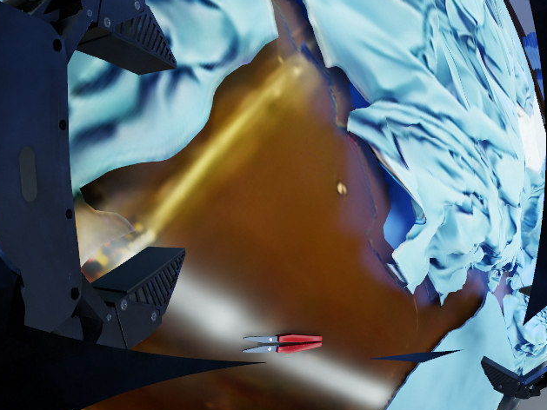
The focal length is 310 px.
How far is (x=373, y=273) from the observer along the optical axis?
427 millimetres

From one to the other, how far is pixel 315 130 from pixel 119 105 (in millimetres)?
247

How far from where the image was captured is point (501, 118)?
1.631 ft

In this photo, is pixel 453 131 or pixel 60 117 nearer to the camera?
pixel 60 117

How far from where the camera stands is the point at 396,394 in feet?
1.418

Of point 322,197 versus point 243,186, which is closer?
point 243,186

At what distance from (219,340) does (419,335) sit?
1.251 feet

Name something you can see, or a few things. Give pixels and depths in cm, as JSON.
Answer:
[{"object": "red handled thread snippers", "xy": [284, 348], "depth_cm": 32.4}]

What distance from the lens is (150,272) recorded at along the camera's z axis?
147 mm

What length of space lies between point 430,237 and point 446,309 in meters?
0.232

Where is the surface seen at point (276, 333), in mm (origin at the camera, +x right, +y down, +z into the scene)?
(3, 146, 333)

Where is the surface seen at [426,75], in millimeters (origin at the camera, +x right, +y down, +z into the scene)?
(224, -193, 394)

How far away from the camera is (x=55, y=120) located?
6.7cm

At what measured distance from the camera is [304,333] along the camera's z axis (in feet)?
1.157

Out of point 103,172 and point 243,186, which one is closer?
point 103,172

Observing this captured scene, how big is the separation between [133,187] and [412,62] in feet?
1.292

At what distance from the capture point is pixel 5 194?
2.04 inches

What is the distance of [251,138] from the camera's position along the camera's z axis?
13.40 inches
